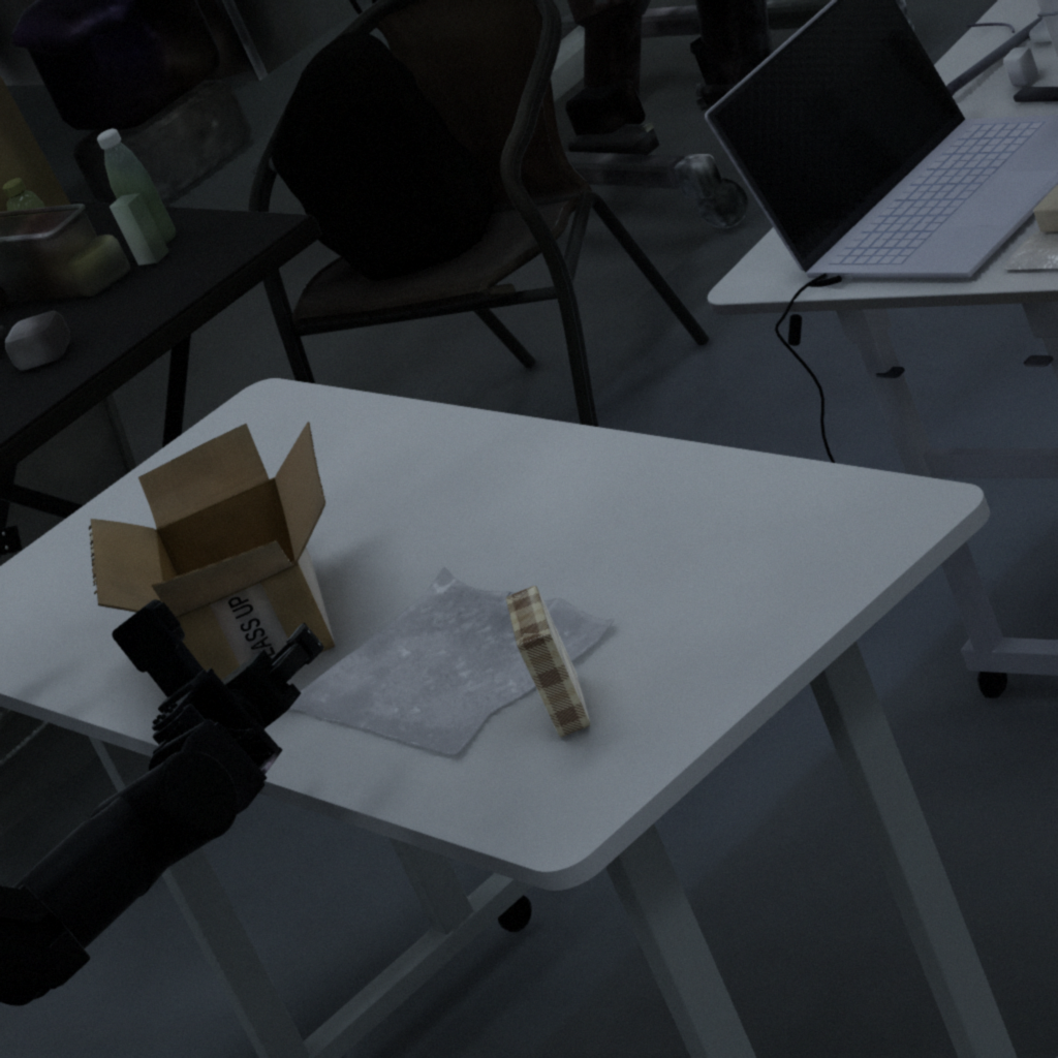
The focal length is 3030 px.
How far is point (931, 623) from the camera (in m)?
4.188
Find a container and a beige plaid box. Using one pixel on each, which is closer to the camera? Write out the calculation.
Container: at (62, 259), depth: about 435.0 cm
Beige plaid box: at (548, 670), depth: about 268.4 cm
Comparison: 268.4 < 435.0
Answer: beige plaid box
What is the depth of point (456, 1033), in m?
3.804
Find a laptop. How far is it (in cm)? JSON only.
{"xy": [843, 90], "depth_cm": 368.4}
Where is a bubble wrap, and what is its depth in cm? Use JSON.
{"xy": [452, 643], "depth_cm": 293.9}
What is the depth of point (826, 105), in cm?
366.3
